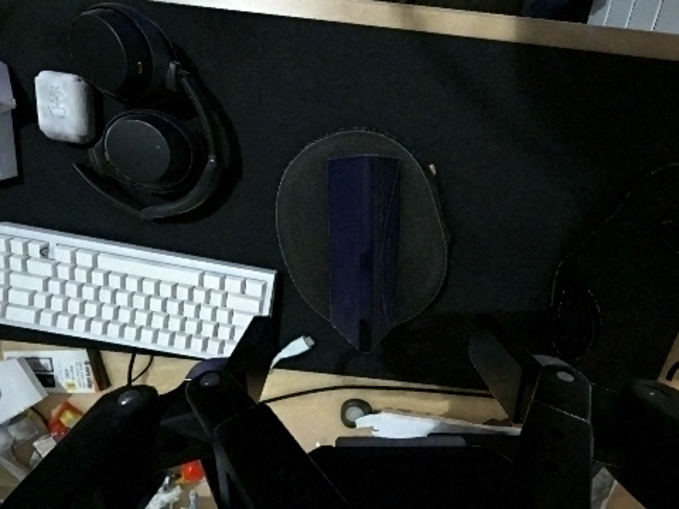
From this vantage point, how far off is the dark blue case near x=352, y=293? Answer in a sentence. The estimated depth of the dark blue case near x=352, y=293 from the camera is 25.9 centimeters.
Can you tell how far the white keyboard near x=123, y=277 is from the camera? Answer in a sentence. The distance between the camera and the white keyboard near x=123, y=277 comes out to 34.7 centimeters.
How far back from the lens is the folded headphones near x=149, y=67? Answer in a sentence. The distance between the lens and the folded headphones near x=149, y=67 is 27.0 centimeters.
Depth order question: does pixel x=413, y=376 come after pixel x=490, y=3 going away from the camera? no
